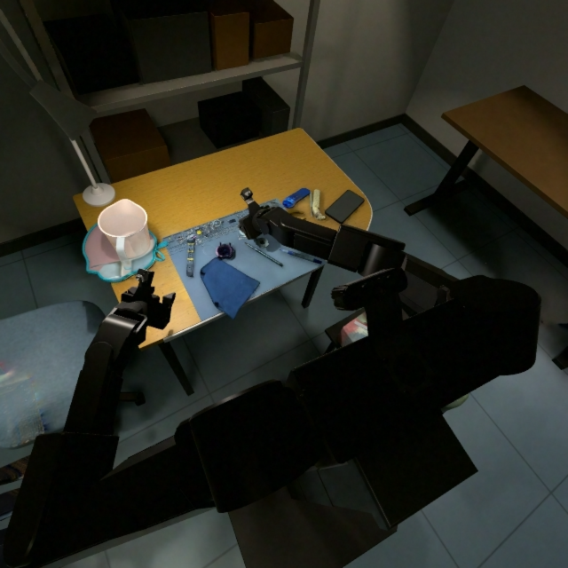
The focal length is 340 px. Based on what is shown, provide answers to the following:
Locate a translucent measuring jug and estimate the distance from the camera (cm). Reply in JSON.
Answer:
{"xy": [119, 216], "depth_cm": 99.2}

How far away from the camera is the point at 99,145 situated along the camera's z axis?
59.82 inches

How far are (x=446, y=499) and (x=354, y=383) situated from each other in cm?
158.7

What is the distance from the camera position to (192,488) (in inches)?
15.35

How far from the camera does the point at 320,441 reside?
0.38 metres

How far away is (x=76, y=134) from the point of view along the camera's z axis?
0.58 metres

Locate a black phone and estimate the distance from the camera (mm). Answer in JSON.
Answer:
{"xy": [343, 209], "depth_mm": 1206}

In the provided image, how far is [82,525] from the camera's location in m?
0.44

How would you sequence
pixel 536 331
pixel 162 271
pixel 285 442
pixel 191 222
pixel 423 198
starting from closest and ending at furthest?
pixel 285 442, pixel 536 331, pixel 162 271, pixel 191 222, pixel 423 198

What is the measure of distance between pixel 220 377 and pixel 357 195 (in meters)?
1.10

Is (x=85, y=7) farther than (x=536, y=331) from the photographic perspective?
Yes

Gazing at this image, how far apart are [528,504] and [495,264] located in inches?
55.02

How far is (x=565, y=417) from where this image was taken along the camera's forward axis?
5.927 feet

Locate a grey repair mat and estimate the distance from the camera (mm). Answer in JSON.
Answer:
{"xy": [272, 279], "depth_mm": 1036}

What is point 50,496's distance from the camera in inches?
18.80

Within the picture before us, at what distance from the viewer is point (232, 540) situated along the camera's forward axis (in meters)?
1.39

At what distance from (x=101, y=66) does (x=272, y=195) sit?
30.13 inches

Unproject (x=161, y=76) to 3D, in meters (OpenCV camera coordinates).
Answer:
(-0.482, -0.813, 1.329)

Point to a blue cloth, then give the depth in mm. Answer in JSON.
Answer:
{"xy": [232, 287], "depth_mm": 1000}

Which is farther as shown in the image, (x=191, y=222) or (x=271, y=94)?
(x=271, y=94)

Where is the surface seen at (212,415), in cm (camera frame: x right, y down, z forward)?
(-7.7, 14.2, 36.5)
